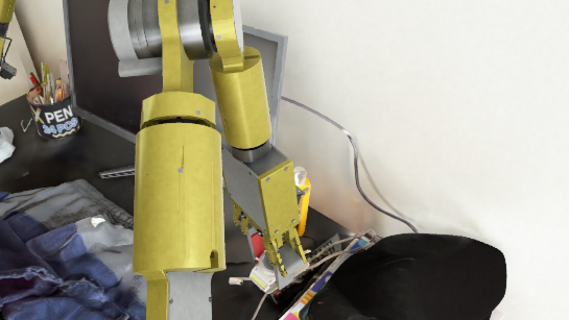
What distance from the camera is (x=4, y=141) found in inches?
40.99

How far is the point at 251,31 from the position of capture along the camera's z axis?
704 mm

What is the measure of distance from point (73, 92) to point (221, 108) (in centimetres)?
67.1

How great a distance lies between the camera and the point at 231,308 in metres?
0.782

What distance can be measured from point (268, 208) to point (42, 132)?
807mm

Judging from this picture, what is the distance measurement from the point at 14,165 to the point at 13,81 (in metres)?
0.609

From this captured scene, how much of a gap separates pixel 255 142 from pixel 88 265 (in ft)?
1.668

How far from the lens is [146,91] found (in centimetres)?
87.4

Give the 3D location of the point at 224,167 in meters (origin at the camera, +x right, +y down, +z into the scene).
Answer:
(-0.067, 0.008, 0.538)

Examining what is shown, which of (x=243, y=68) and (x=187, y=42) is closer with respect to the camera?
(x=187, y=42)

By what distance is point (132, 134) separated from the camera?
0.936 m

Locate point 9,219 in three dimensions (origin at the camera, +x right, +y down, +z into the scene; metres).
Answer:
(-0.511, 0.110, 0.877)

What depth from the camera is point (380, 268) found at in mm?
674

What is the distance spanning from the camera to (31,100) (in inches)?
42.35

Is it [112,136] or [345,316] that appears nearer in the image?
[345,316]

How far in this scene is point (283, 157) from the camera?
486 mm

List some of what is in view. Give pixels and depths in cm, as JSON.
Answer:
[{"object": "black cap", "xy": [432, 276], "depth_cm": 65.9}]

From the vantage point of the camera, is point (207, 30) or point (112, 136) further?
point (112, 136)
